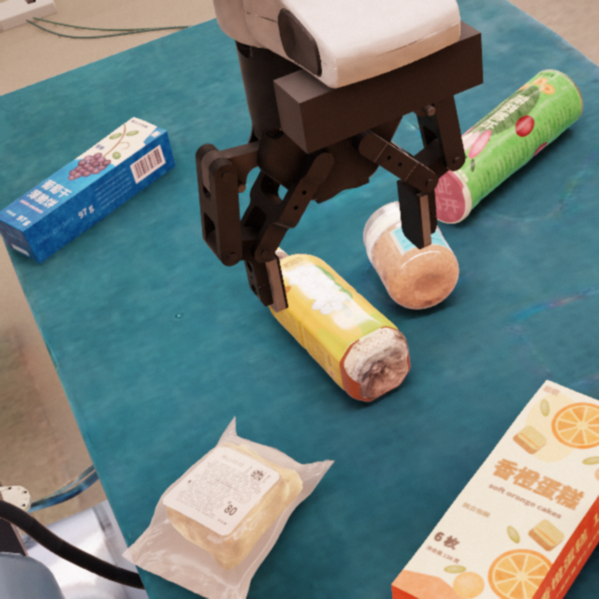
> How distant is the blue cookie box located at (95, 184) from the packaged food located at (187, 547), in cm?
Roughly 49.4 centimetres.
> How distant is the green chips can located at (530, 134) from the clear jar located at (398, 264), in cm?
Roughly 24.3 centimetres.
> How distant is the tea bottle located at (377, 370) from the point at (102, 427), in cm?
Roughly 24.7 centimetres.
